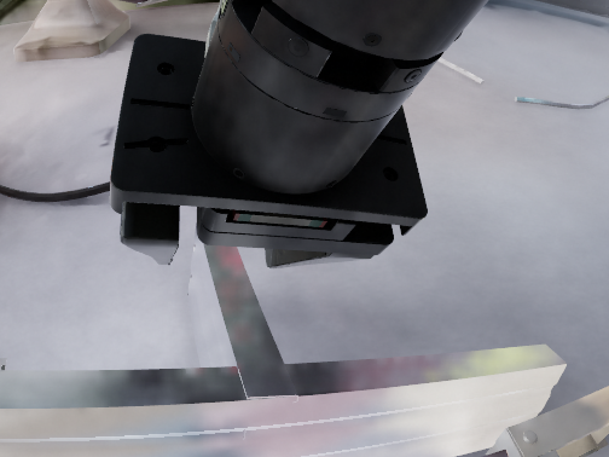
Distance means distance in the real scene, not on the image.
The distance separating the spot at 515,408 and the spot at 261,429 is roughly 115 millimeters.
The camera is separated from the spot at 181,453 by 138 millimeters.
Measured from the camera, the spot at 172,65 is 157 millimeters away.
